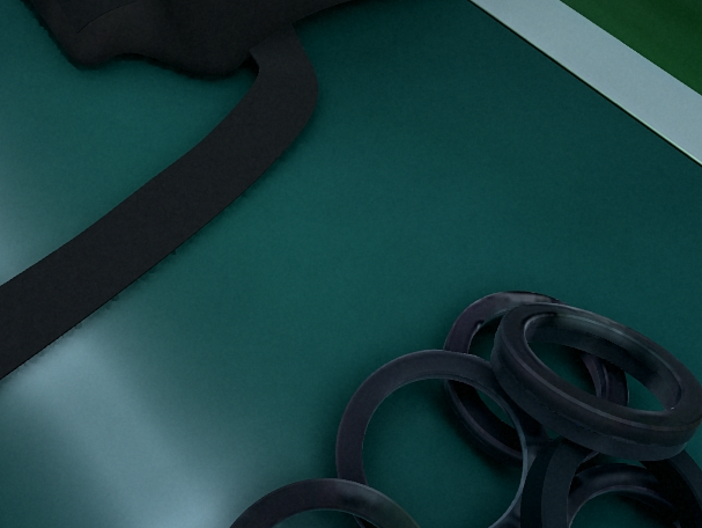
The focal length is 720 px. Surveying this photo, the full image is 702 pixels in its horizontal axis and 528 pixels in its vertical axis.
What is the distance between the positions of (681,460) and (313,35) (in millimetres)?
217

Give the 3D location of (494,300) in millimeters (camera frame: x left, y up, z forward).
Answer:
(-45, -12, 226)

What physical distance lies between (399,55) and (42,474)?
8.43 inches

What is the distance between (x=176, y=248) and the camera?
0.763 feet

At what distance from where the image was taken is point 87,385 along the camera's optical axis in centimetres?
20.4

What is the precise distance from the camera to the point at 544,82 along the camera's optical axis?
1.022ft

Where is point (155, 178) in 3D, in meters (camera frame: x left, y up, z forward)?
(0.066, 0.029, 0.242)

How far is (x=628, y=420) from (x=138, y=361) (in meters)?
0.134

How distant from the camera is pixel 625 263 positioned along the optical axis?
259 mm

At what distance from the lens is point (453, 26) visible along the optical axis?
0.326 m

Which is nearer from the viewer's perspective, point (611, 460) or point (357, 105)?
point (611, 460)

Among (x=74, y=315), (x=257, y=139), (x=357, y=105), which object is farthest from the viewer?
(x=357, y=105)

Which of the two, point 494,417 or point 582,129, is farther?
point 582,129

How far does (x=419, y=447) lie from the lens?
0.681 ft

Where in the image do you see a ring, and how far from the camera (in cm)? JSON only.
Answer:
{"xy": [394, 518], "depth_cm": 17.0}

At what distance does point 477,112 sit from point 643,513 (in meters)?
0.163

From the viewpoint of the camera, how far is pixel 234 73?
0.287 meters

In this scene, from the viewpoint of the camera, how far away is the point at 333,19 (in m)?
0.316
